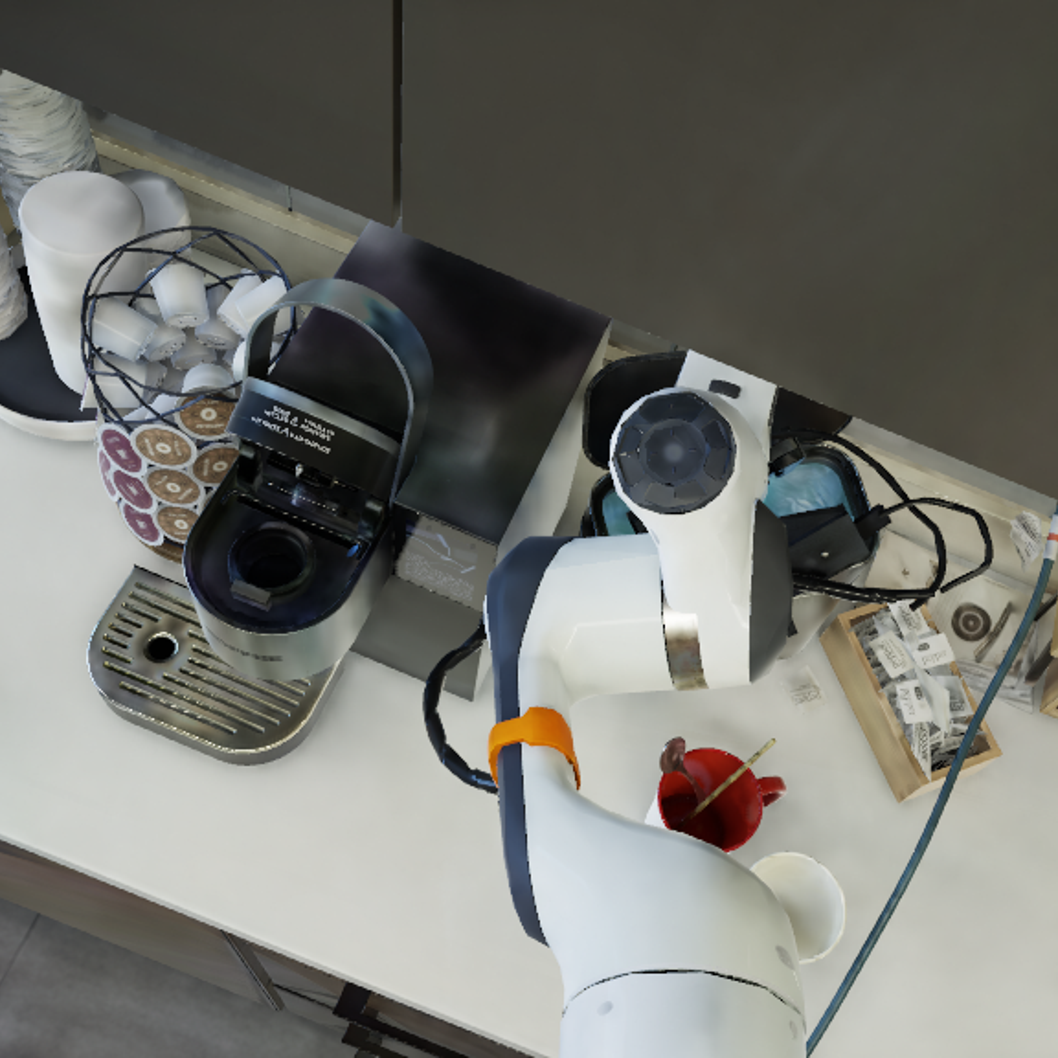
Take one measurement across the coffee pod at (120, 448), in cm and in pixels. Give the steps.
Physical span ≈ 5.0 cm
Edge pixels: (103, 424), (140, 477)
Span in pixels = sqrt((140 - 103)^2 + (477 - 424)^2) = 65 px
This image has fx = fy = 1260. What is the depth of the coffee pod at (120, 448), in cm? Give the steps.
Depth = focal length * physical span / span in pixels = 1260 * 5.0 / 65 = 96.9 cm
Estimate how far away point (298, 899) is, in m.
1.058
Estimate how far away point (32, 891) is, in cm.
148.2
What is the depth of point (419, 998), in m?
1.040
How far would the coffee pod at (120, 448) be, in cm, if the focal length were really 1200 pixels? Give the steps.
Depth = focal length * physical span / span in pixels = 1200 * 5.0 / 65 = 92.3 cm
